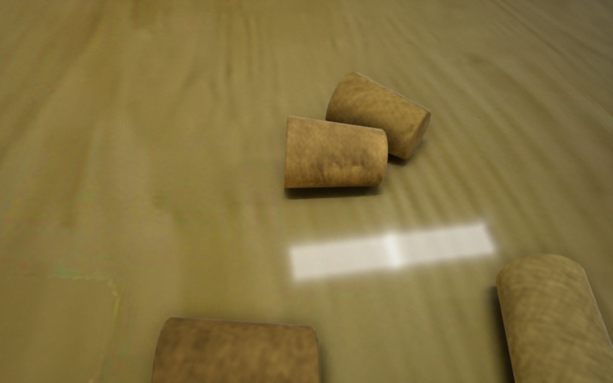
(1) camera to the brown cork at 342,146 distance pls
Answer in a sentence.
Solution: The camera is 12.3 cm from the brown cork at 342,146.
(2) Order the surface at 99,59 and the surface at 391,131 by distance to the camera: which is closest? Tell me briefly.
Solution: The surface at 391,131.
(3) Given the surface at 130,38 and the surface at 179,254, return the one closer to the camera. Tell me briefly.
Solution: The surface at 179,254, I think.
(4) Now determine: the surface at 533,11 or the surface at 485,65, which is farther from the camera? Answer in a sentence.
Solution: The surface at 533,11 is further away.
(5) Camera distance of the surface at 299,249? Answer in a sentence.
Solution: Its depth is about 12.0 cm.
